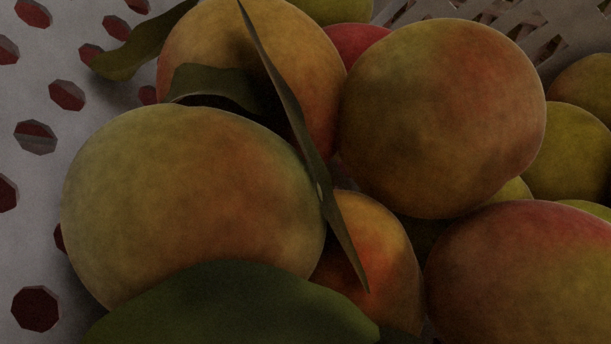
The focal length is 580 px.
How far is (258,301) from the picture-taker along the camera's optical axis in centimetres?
10.5

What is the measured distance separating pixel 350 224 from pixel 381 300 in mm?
20

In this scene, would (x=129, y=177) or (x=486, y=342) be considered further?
(x=486, y=342)

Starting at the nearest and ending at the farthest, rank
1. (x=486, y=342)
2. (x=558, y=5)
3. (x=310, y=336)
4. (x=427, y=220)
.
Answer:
1. (x=310, y=336)
2. (x=486, y=342)
3. (x=427, y=220)
4. (x=558, y=5)

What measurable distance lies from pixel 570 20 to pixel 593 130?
0.07m

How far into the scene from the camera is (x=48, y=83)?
164 mm

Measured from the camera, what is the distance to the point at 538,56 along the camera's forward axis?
38.1 cm

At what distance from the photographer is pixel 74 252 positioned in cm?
11.4

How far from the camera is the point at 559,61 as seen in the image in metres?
0.27

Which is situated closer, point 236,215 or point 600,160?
point 236,215

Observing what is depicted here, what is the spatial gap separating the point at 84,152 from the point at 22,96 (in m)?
0.05

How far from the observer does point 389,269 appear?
0.14 meters

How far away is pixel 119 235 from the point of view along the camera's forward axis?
0.11m

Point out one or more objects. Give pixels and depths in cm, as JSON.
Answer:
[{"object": "leaf", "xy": [240, 85], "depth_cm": 14.2}, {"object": "peach", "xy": [416, 142], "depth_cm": 14.1}]

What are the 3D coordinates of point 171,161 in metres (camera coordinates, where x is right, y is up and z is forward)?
(-0.026, 0.002, 0.112)

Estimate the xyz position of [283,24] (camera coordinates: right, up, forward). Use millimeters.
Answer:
(-6, 39, 155)

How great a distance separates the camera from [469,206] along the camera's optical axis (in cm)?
15.3

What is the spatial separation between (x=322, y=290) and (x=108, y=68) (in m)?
0.10
